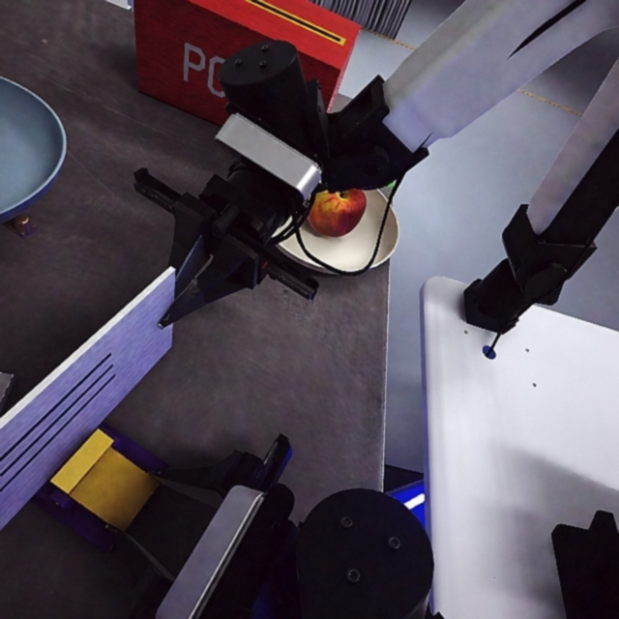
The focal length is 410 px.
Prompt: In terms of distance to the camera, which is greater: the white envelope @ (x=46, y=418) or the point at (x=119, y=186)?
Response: the point at (x=119, y=186)

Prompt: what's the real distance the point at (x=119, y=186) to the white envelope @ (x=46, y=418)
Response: 33.9 centimetres

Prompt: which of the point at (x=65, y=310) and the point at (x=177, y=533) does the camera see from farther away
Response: the point at (x=65, y=310)

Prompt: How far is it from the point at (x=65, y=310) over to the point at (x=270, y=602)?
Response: 31.2 centimetres

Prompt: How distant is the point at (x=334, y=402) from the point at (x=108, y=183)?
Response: 36.4 centimetres

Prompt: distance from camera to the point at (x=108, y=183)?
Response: 48.0 centimetres

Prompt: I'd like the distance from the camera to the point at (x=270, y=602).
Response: 20.4 centimetres

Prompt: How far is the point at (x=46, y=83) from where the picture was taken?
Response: 53.9 centimetres

